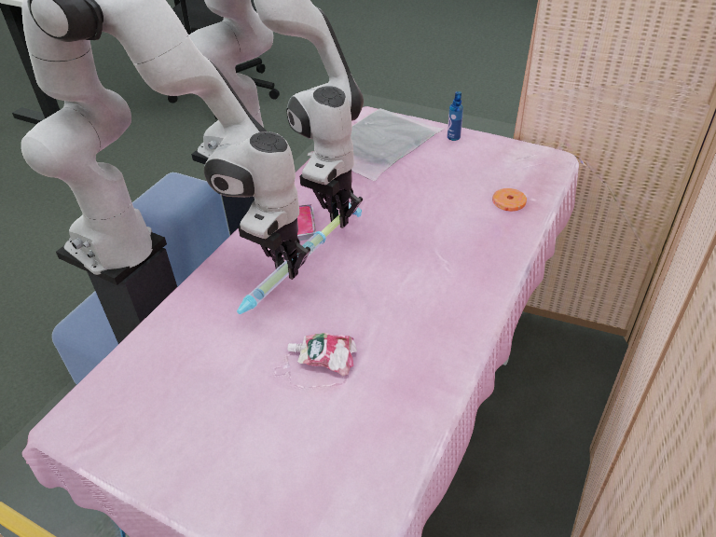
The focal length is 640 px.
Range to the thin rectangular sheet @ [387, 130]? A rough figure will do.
roughly 1.9 m
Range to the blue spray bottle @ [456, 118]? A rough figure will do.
roughly 1.9 m
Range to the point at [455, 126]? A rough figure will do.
roughly 1.9 m
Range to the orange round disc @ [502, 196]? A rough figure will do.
roughly 1.7 m
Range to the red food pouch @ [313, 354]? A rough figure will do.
roughly 1.3 m
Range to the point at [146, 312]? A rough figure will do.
roughly 1.6 m
